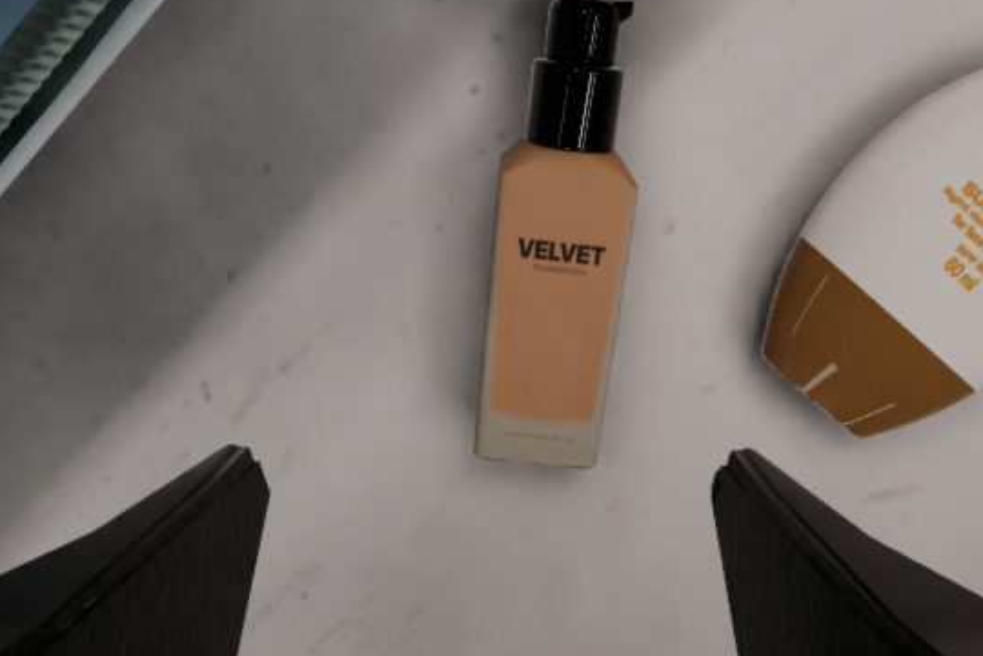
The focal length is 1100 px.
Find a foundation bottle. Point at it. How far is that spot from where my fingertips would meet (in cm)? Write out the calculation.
Where the fingertips would meet: pixel (483, 452), depth ≈ 14.2 cm
Foundation bottle: pixel (563, 358), depth ≈ 23.5 cm
Forward = object depth − fingertip depth = 23.5 − 14.2 = 9.3 cm
Right of the fingertips ≈ 1.2 cm
Down from the fingertips ≈ -1.7 cm
Total distance = √(forward² + right² + down²) = √(9.3² + 1.2² + (-1.7)²) = 9.5 cm
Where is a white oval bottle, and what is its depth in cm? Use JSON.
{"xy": [958, 210], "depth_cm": 23.1}
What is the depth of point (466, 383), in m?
0.266
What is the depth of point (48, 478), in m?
0.271
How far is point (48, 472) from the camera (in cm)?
27.0
